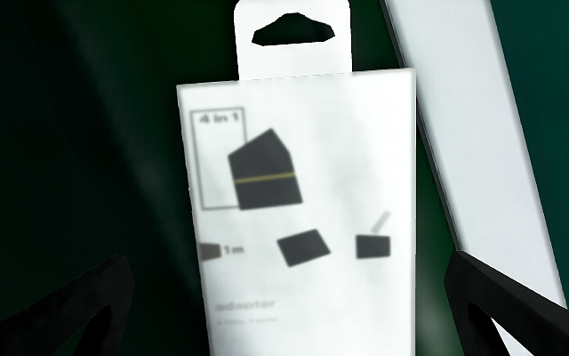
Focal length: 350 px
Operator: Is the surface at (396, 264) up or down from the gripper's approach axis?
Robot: You'd move down.
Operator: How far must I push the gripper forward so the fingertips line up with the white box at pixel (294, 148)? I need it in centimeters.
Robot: 4.9 cm ahead.
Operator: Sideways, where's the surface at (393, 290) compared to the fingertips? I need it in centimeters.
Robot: 4.7 cm to the right or so.
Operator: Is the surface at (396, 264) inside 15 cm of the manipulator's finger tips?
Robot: Yes.
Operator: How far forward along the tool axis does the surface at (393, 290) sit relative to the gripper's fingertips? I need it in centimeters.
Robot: Looks like 2.8 cm.
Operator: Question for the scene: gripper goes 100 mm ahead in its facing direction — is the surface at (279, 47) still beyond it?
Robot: No.
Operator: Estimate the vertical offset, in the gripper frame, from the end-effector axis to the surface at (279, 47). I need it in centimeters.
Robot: It's 5.4 cm up in the gripper's frame.
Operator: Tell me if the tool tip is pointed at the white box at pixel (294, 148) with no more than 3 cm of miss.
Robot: Yes.
